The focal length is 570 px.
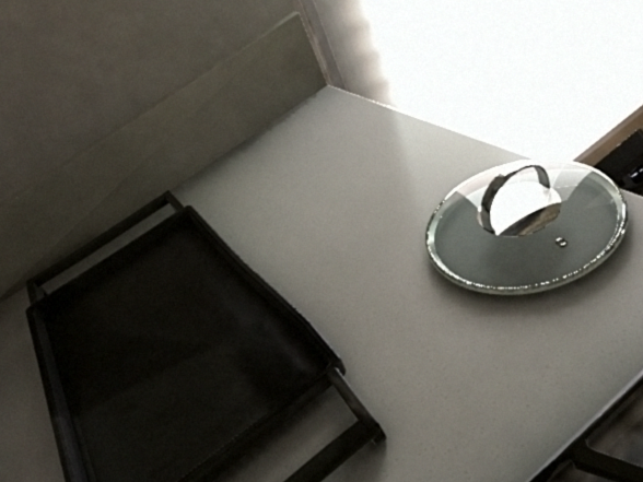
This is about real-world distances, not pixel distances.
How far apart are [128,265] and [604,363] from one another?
0.539 meters

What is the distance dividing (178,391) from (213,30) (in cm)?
51.6

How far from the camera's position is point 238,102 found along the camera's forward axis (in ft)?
2.792

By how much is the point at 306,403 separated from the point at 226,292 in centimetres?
18.6

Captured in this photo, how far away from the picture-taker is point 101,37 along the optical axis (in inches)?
29.44

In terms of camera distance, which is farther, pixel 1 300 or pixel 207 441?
pixel 1 300

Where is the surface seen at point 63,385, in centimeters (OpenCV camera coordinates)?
(-25.5, 14.5, 57.5)

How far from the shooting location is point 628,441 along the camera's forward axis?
33.8cm

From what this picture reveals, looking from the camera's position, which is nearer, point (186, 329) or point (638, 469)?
point (638, 469)

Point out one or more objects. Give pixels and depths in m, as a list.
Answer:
- black tray (185, 307): 0.602 m
- glass pot lid (518, 234): 0.480 m

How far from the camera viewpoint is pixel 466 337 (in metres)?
0.453

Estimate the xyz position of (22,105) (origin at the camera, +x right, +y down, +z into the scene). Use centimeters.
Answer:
(-36.1, -16.1, 73.1)

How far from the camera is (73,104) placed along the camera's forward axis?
0.759 m

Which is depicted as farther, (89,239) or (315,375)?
(89,239)

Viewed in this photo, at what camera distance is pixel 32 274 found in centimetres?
79.2

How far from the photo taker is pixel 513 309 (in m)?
0.455

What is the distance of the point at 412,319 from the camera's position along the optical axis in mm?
488

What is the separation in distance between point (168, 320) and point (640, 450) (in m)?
0.441
